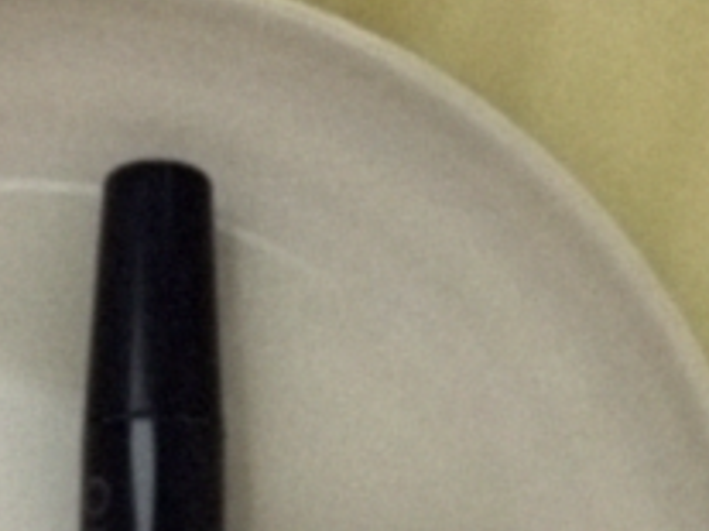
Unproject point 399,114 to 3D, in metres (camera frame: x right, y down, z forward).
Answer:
(0.006, -0.019, 0.108)

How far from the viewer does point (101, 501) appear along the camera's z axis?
83mm

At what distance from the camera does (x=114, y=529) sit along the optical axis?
81mm

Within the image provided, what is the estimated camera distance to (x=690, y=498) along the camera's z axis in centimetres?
10.1

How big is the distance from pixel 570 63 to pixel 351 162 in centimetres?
5.1

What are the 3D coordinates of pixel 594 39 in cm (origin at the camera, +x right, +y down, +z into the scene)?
(4.3, -3.9, 14.1)

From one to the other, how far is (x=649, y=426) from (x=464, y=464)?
2.5cm

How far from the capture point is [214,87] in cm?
10.9

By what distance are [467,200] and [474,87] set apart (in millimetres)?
31

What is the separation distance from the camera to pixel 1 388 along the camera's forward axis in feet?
0.326

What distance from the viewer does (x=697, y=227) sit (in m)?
0.133

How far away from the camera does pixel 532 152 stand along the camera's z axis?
0.105 m

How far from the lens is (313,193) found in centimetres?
11.2

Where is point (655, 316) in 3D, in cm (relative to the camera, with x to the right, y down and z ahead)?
(3.8, 0.6, 10.2)

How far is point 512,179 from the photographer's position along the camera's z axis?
106mm

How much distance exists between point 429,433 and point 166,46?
0.061 meters

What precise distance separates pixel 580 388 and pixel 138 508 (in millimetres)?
58
